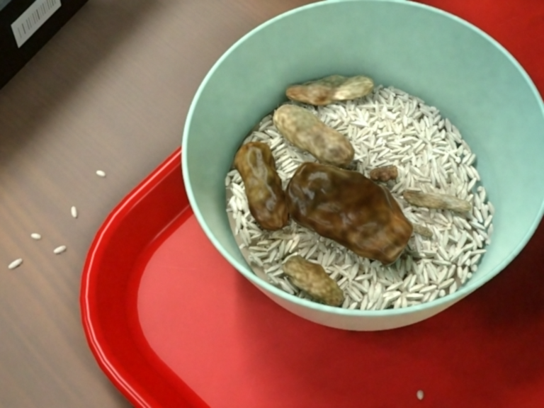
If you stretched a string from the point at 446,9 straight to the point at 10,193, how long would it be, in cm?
About 19.2cm apart.
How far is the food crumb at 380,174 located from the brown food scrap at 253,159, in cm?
It comes to 4.4cm.
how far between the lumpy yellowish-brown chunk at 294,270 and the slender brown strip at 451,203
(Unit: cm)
About 6.2cm.
